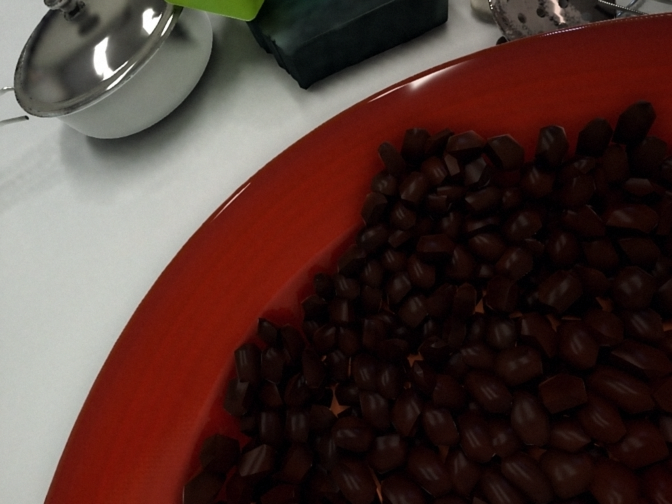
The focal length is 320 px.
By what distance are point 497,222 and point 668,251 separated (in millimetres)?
37

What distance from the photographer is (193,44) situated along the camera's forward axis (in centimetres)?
14.2

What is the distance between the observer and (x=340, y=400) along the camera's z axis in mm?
83

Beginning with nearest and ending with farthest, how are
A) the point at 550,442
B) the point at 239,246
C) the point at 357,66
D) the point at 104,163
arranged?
the point at 550,442 → the point at 239,246 → the point at 357,66 → the point at 104,163

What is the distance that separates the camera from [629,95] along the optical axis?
0.076 m

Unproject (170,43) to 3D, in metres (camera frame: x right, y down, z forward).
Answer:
(-0.068, -0.086, 0.132)

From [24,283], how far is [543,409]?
199 millimetres

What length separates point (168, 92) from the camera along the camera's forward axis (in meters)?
0.142

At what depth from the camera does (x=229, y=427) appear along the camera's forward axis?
0.086 meters

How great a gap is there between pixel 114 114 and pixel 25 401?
11.9cm

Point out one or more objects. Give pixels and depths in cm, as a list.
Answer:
- silver pan (138, 98): 13.6 cm

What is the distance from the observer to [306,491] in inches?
3.05

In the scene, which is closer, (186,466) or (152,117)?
(186,466)

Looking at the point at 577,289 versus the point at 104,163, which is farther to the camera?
the point at 104,163

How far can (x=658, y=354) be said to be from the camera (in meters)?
0.062

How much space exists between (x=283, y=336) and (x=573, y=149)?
8.5cm

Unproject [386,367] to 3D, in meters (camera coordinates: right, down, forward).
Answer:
(0.012, 0.028, 0.076)

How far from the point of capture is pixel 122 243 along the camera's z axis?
135mm
